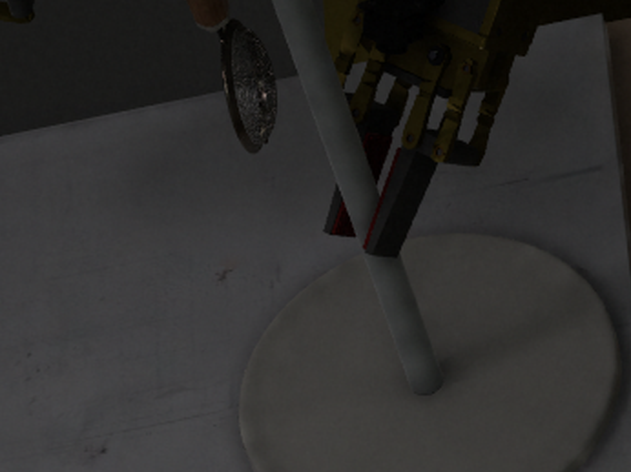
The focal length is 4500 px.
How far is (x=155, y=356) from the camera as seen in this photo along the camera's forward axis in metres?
2.50

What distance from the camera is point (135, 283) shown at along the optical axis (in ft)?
8.35

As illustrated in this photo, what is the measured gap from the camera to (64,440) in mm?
2478

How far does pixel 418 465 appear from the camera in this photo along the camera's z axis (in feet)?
7.85

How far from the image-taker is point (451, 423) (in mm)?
2406

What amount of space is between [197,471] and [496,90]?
0.29 metres

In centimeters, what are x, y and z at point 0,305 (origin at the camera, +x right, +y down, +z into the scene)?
(-17.9, 3.9, 255.8)

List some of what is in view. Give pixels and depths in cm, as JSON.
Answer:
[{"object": "white stand", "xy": [455, 434], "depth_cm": 240.0}]

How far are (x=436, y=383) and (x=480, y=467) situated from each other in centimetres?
6.2

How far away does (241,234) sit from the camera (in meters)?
2.55

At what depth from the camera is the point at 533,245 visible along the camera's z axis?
2.49 metres

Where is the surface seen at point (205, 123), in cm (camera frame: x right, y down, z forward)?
(-6.4, -6.6, 261.5)

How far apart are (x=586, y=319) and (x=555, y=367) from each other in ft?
0.11

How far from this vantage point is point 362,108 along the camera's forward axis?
2320 mm
